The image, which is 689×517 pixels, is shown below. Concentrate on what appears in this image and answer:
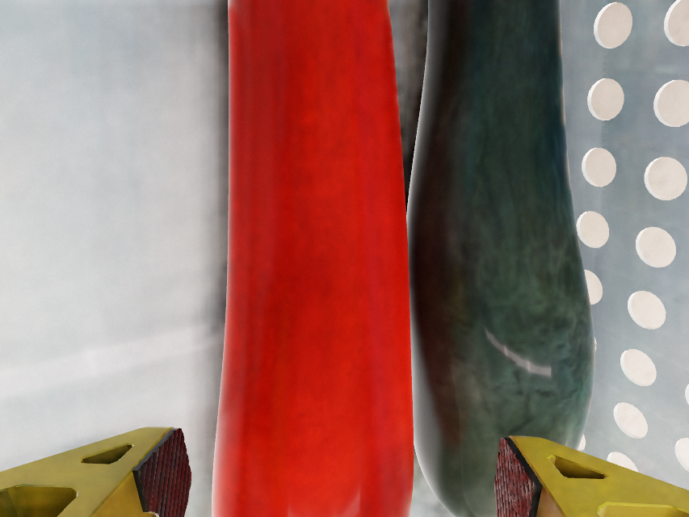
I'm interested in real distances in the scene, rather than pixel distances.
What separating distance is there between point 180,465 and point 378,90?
7.0cm

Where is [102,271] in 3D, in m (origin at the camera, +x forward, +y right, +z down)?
(0.105, -0.046, 0.002)

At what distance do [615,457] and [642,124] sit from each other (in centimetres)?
14.7

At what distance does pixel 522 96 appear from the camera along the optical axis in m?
0.103

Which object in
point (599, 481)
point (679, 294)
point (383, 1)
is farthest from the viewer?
point (679, 294)

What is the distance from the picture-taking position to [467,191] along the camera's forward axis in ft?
0.351

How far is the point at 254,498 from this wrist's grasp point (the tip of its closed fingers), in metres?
0.023

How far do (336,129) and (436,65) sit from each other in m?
0.030

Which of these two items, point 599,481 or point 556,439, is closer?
point 599,481

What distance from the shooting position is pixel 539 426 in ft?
0.388

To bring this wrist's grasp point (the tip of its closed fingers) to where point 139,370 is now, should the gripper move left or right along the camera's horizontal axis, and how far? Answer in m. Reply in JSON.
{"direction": "left", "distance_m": 0.041}

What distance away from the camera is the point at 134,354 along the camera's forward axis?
112 millimetres

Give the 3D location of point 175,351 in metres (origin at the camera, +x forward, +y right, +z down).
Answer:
(0.116, -0.035, 0.020)

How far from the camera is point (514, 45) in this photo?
0.333 ft

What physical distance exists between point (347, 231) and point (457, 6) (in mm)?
46

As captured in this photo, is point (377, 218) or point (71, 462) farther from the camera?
point (377, 218)

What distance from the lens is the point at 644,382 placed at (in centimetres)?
20.7

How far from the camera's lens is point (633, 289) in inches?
4.97

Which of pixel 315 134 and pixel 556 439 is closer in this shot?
pixel 315 134

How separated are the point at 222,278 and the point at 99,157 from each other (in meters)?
0.034

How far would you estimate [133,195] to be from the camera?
10.3cm

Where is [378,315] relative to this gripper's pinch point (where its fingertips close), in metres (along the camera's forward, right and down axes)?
(0.009, 0.007, -0.023)

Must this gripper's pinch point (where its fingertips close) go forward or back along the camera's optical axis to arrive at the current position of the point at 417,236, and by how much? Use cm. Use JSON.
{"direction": "forward", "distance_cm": 2.2}

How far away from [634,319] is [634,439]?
30 millimetres

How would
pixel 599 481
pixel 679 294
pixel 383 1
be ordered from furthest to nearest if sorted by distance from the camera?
pixel 679 294 → pixel 383 1 → pixel 599 481

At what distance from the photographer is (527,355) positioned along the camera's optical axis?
111mm

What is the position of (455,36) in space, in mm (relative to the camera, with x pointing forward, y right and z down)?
(104, 20, -41)
